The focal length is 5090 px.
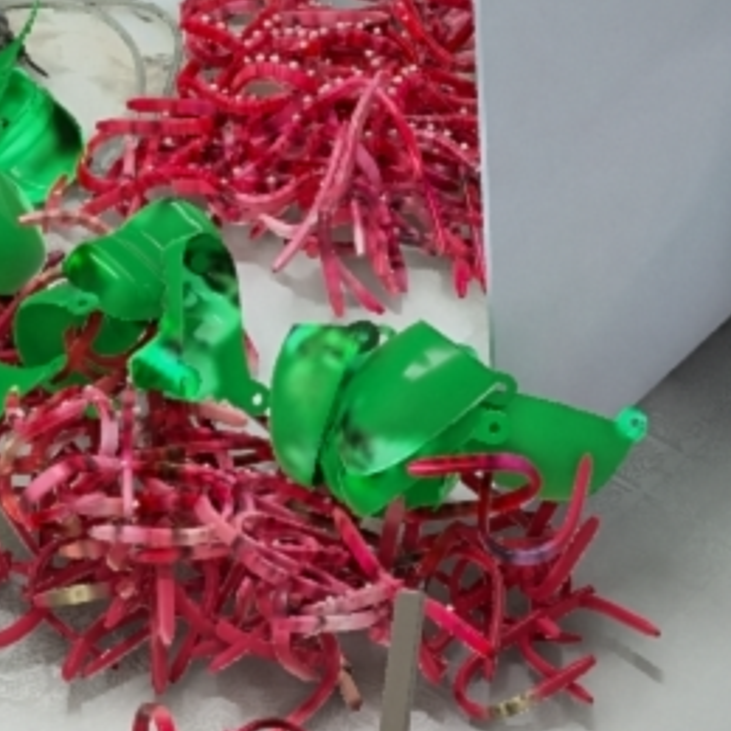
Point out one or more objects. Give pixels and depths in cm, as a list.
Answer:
- curved green plastic shell (406, 386): 284.6 cm

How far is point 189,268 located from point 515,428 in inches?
9.10

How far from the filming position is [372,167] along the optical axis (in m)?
3.158

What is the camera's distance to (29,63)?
3305 mm

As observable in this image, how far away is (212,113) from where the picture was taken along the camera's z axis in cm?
323.1

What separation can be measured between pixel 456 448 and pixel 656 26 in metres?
0.267

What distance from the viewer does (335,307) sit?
311.8cm

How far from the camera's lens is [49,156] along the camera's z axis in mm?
3237

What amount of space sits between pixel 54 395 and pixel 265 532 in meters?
0.145

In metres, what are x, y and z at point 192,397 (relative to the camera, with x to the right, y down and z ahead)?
(-0.101, 0.019, 2.966)

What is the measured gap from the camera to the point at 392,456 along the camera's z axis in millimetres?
2854

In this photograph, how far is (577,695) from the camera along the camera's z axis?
113.26 inches

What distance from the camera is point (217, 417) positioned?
116.24 inches

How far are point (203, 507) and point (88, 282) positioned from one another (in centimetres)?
15.5

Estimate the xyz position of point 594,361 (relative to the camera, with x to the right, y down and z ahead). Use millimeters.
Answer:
(135, -2, 3014)
